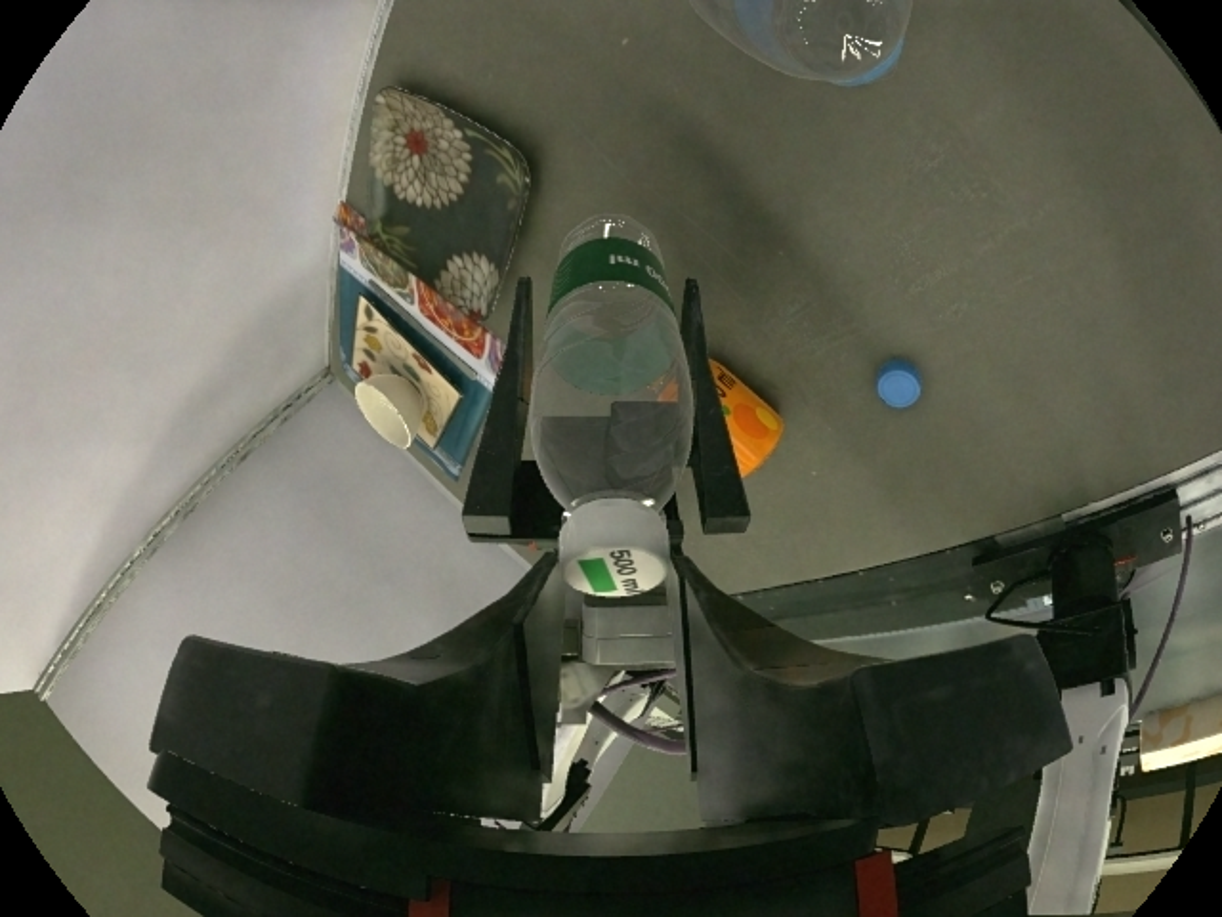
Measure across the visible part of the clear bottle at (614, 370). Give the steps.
True size ≈ 5.7 cm
Opposite edges: (534, 370), (689, 370)
Apparent size = 689 - 534 = 155 px
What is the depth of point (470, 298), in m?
0.441
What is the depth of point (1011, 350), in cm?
23.0
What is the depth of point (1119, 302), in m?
0.160
